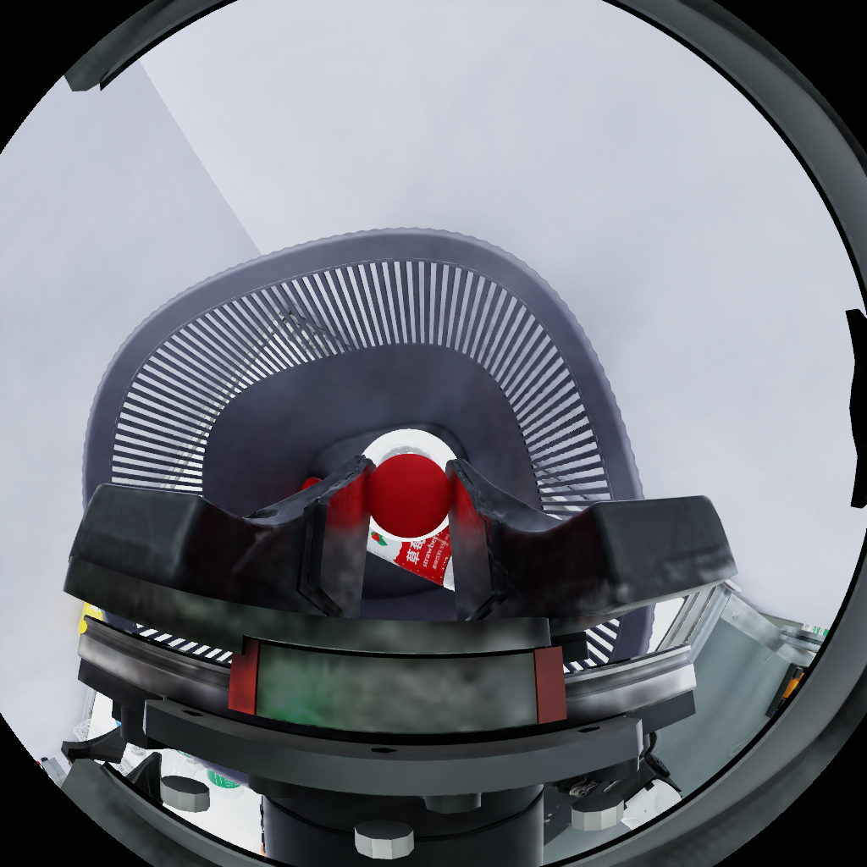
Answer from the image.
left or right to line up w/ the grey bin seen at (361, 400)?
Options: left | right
left
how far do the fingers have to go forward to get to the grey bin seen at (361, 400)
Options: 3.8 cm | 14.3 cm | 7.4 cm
14.3 cm
